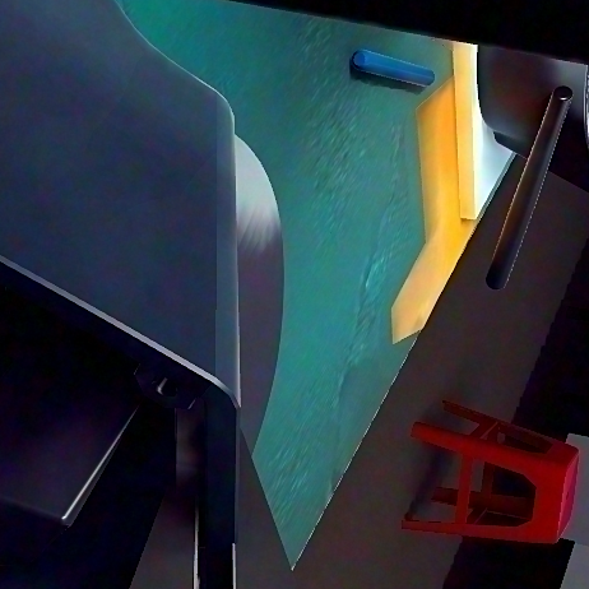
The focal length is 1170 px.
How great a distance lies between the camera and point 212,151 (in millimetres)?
138

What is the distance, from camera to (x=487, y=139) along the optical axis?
2.280 feet

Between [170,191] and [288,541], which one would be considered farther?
[288,541]

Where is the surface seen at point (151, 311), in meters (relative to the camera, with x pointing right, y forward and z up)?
(-0.013, 0.108, -0.002)

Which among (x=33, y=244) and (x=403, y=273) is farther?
(x=403, y=273)

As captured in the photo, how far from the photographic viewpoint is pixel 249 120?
0.423 m

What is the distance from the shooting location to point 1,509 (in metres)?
0.161

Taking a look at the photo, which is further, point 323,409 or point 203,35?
point 323,409

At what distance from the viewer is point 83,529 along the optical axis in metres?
0.168

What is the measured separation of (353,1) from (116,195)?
44 millimetres

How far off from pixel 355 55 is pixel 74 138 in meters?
0.389

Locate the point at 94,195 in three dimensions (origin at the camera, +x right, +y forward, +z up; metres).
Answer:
(-0.020, 0.118, 0.010)

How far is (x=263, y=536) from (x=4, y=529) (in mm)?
58

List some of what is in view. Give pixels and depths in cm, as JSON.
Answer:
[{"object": "blue pen", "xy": [388, 68], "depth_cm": 52.2}]

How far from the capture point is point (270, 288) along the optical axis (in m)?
0.314

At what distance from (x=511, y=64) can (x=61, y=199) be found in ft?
1.808

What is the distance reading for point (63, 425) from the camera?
17.0cm

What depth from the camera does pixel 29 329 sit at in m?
0.185
